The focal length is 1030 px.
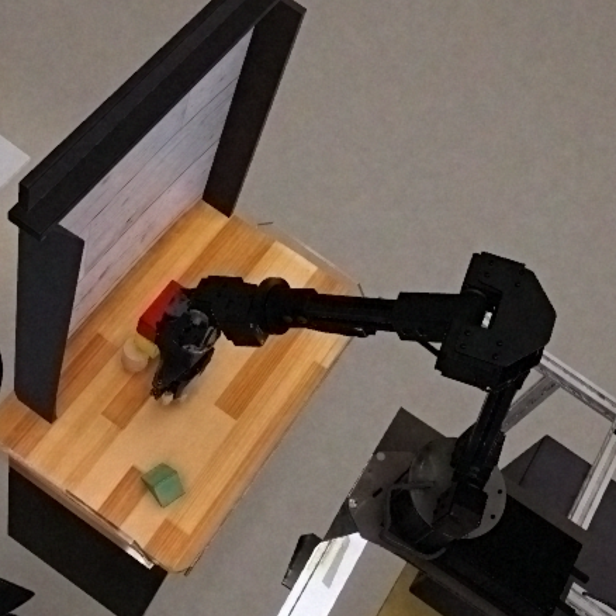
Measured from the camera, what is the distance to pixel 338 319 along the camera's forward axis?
0.855m

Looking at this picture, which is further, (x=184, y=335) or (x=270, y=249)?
(x=270, y=249)

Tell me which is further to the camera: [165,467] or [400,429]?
[400,429]

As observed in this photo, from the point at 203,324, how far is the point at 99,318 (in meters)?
0.256

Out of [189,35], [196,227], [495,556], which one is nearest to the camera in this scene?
[189,35]

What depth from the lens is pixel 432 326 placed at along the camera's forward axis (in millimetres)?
795

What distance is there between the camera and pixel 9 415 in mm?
1059

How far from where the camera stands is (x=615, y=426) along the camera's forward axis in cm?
123.4

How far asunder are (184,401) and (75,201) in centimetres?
38.8

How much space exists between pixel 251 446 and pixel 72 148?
458 millimetres

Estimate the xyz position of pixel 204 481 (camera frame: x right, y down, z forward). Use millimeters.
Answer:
(-109, 182, 1082)

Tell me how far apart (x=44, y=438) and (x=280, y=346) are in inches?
11.17

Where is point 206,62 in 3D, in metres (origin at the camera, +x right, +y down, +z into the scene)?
(-0.087, -0.208, 0.869)

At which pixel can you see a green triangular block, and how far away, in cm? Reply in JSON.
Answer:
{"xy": [162, 491], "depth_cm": 105.1}

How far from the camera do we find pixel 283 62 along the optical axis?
998mm

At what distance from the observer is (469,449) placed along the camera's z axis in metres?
0.933

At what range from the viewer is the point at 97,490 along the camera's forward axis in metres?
1.048

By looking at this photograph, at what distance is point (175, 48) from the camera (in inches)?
32.51
